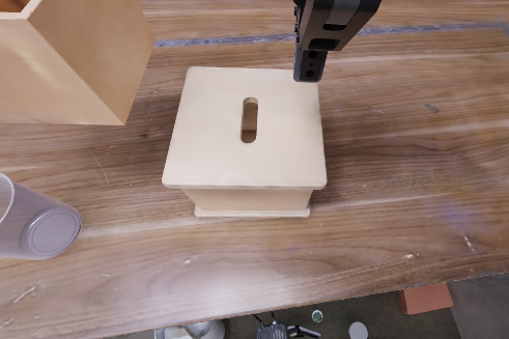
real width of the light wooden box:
149 mm
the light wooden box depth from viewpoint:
221 mm
